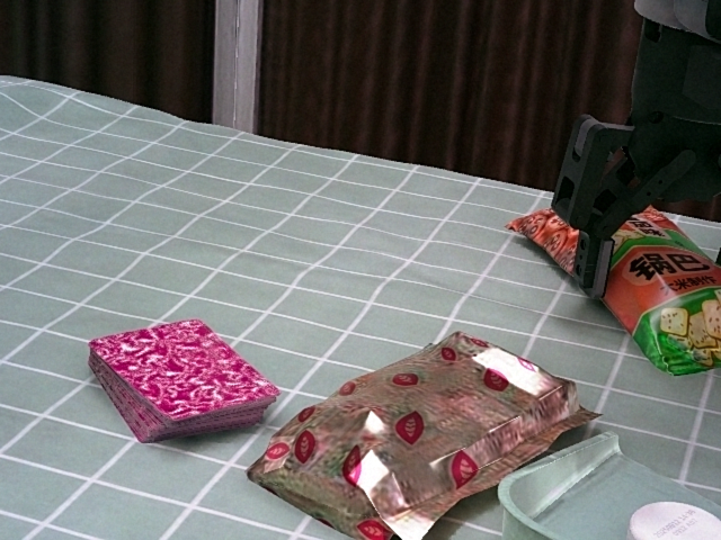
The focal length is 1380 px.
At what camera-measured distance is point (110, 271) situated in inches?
31.35

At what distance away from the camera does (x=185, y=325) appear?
0.696 m

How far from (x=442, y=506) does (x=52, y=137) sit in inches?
21.62

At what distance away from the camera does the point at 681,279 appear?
2.529 feet

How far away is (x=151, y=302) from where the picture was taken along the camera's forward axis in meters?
0.763

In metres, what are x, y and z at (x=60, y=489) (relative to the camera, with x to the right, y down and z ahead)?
(-0.127, 0.093, 0.583)

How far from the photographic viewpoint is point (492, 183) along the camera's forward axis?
38.70 inches

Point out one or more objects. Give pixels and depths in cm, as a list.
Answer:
- shiny brownish bag (436, 425): 60.6 cm

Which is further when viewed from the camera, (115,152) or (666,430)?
(115,152)

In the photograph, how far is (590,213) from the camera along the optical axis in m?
0.760

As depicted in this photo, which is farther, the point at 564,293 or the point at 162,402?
the point at 564,293

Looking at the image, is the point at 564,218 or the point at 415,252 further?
the point at 415,252

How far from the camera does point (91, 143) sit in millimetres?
1006

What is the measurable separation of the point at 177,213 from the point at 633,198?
299mm

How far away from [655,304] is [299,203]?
270 millimetres

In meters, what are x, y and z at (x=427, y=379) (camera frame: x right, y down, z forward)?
(0.031, 0.051, 0.642)

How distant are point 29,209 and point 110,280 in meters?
0.122

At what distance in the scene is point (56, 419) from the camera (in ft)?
2.090
